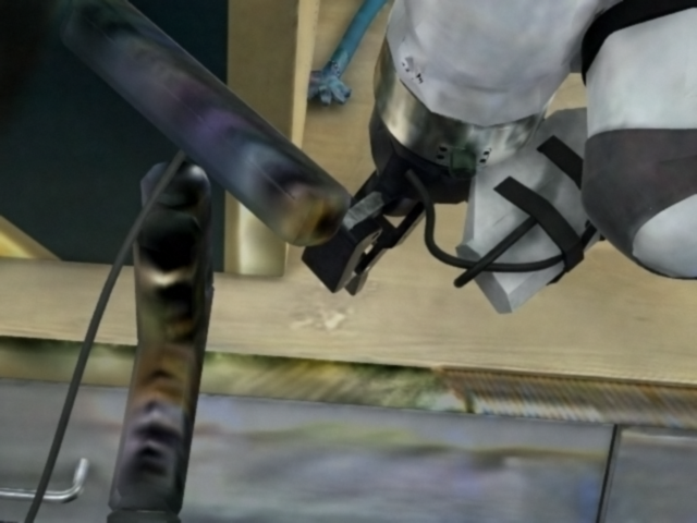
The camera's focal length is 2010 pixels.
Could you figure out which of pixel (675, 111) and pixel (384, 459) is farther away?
Pixel (384, 459)

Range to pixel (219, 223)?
4.0 feet

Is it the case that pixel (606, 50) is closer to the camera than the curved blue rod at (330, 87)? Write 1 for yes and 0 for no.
1

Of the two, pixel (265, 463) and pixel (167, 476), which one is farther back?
Pixel (265, 463)

